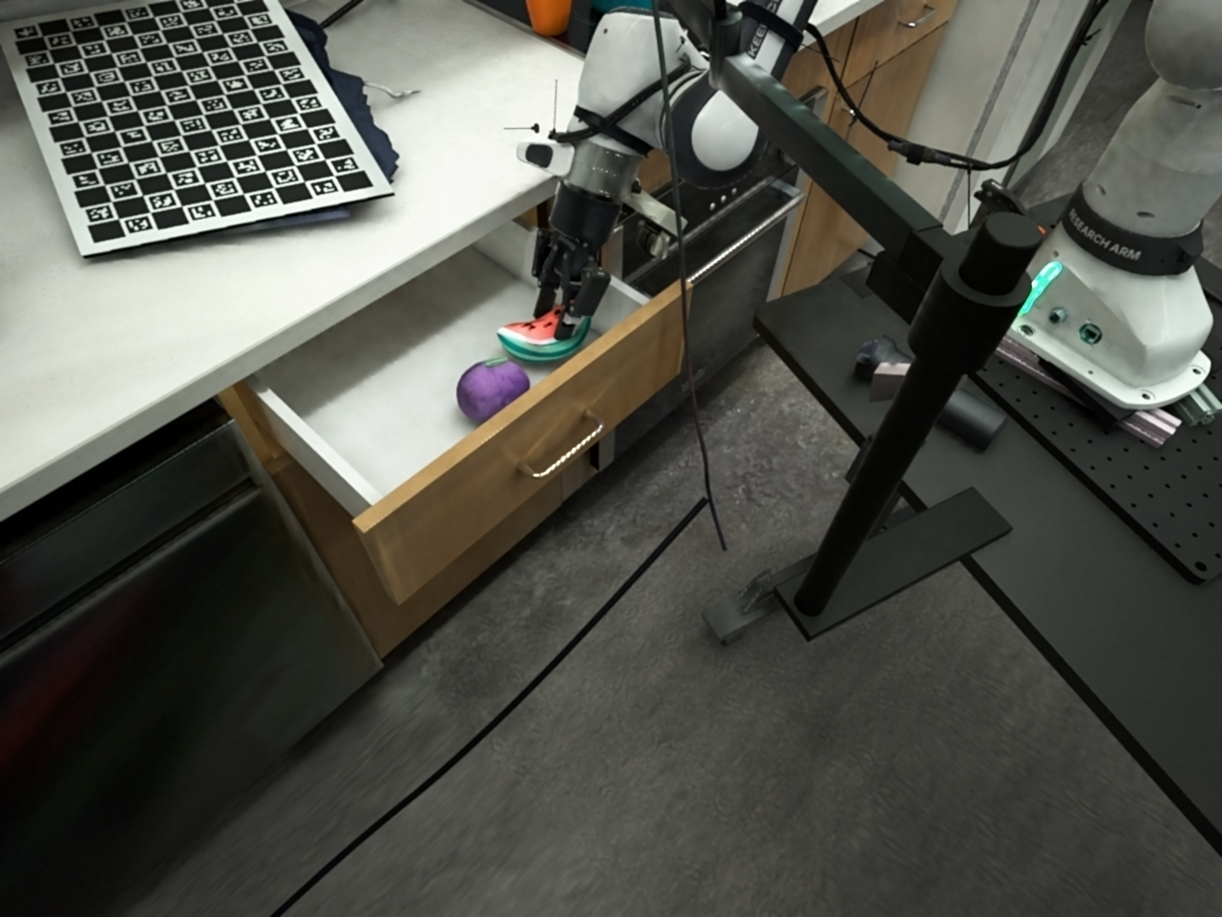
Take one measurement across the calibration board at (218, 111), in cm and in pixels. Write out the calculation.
Real size ≈ 33.4 cm
Opposite edges: (37, 141), (333, 93)
Apparent size = √((333 - 37)² + (141 - 93)²) = 300 px
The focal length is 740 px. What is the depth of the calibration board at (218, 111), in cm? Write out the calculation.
Distance from the camera = focal length · real size / apparent size = 740 · 33.4 / 300 = 82.4 cm
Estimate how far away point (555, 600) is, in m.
1.529
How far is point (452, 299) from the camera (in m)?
1.008
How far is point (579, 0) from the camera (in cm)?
118.5
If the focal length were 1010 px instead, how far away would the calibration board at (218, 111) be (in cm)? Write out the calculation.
Distance from the camera = focal length · real size / apparent size = 1010 · 33.4 / 300 = 112.4 cm
